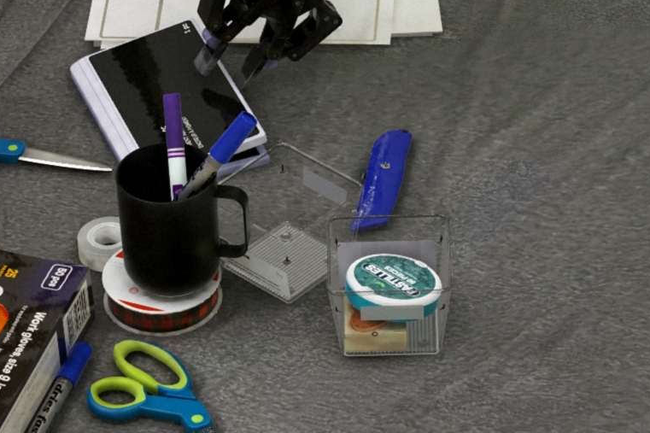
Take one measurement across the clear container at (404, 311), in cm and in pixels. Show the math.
Actual size ≈ 11.8 cm
Opposite edges: (387, 215), (392, 355)
Size in the image = √((392 - 387)² + (355 - 215)²) = 140 px
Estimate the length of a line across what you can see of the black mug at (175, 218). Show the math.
Actual size ≈ 10.7 cm
Opposite edges: (119, 224), (249, 211)
Size in the image = √((249 - 119)² + (224 - 211)²) = 131 px
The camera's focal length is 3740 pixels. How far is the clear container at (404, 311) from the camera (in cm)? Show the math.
Depth = focal length · actual size / size in the image = 3740 · 11.8 / 140 = 315.2 cm
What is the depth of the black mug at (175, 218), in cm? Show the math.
Depth = focal length · actual size / size in the image = 3740 · 10.7 / 131 = 305.5 cm
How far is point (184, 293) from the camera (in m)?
3.075
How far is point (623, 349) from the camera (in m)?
3.059
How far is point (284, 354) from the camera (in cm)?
306.4
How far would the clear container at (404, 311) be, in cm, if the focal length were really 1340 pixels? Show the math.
Depth = focal length · actual size / size in the image = 1340 · 11.8 / 140 = 112.9 cm
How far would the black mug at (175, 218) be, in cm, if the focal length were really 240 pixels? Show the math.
Depth = focal length · actual size / size in the image = 240 · 10.7 / 131 = 19.6 cm
